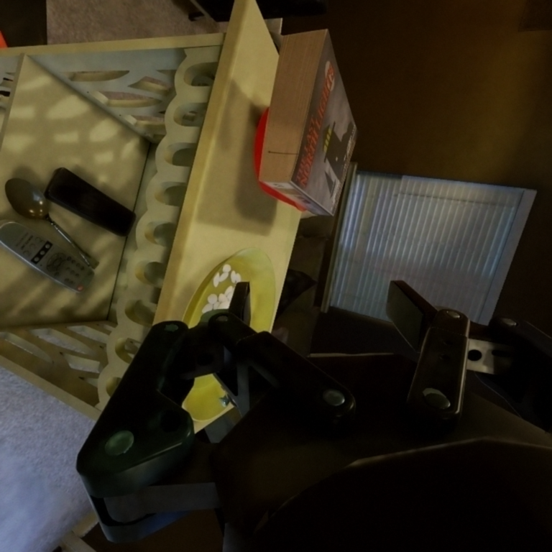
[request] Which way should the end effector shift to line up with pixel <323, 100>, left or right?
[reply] Pixel <323, 100>? right.
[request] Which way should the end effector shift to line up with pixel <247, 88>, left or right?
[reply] Pixel <247, 88>? left.
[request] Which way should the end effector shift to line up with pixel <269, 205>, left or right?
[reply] Pixel <269, 205>? left.
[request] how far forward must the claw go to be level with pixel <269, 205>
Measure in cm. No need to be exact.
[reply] Estimated 22 cm.
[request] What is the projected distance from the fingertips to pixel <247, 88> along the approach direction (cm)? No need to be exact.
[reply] That'd be 16 cm.
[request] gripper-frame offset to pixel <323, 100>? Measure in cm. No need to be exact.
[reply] The gripper should go 2 cm right, 11 cm up and 11 cm forward.
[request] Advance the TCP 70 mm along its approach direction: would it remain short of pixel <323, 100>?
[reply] yes
